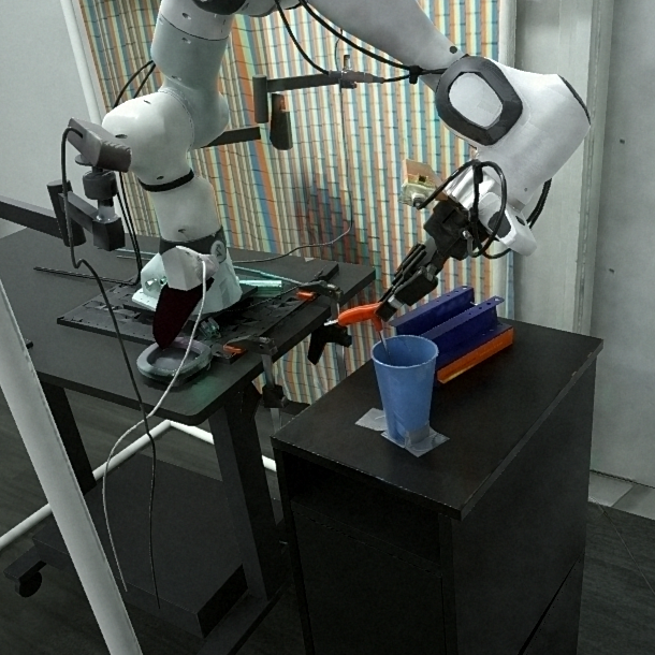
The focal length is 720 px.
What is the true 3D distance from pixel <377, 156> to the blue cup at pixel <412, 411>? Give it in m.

Around 1.27 m

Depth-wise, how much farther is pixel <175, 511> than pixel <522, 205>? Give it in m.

Around 1.11 m

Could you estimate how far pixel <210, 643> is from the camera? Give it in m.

Around 1.69 m

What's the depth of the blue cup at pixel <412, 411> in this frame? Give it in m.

Around 0.98 m

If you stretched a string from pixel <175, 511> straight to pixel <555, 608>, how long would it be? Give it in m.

Around 1.06 m

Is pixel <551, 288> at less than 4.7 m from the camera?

Yes

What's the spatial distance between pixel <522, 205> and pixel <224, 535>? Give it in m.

Around 1.32 m

